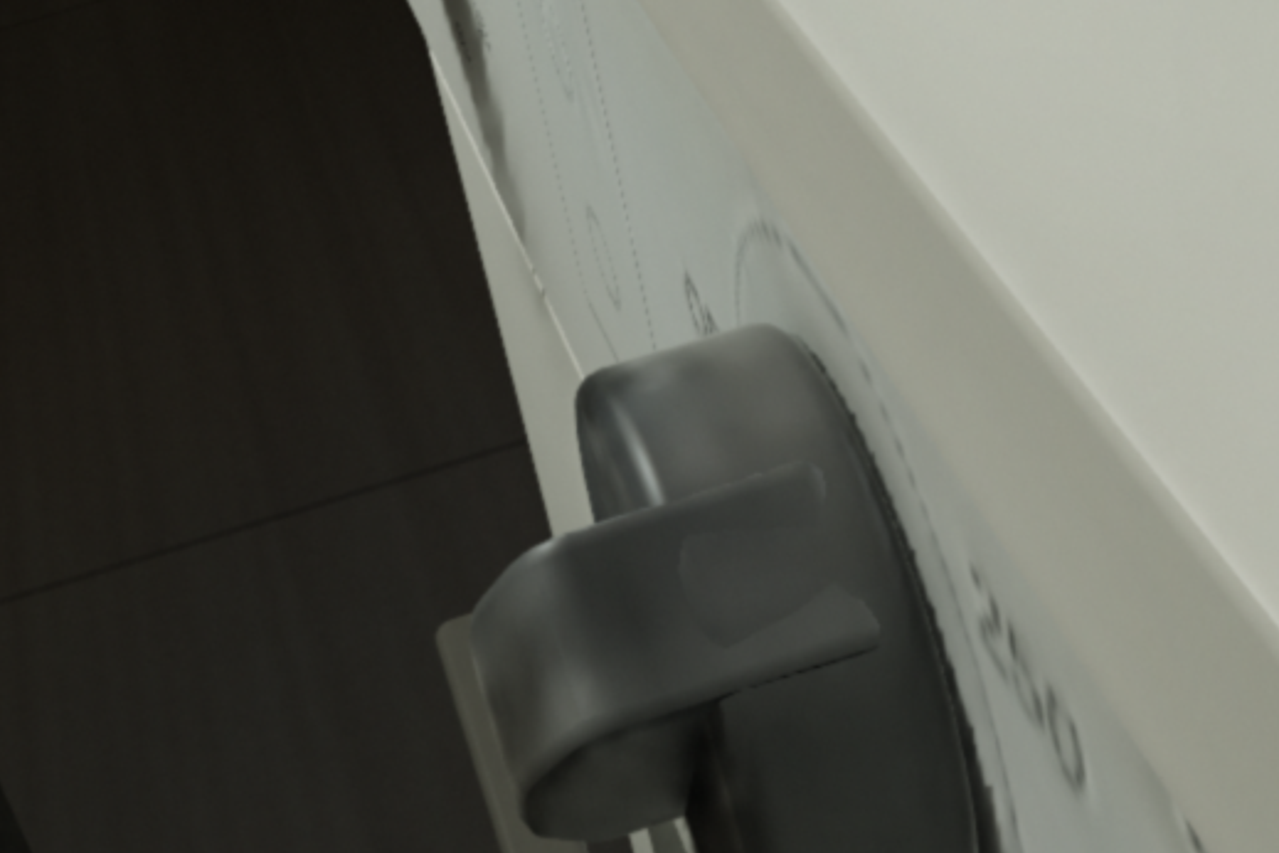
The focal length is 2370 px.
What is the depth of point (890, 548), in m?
0.134
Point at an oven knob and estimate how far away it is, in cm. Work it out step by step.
Location: (696, 632)
Endpoints: (495, 736), (921, 603)
Size in the image = sqrt((921 - 495)^2 + (736 - 603)^2) = 446 px
Physical size: about 2.7 cm
Depth = focal length * physical size / size in the image = 2370 * 2.7 / 446 = 14.3 cm
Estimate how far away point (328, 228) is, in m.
1.212
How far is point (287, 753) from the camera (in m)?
0.895
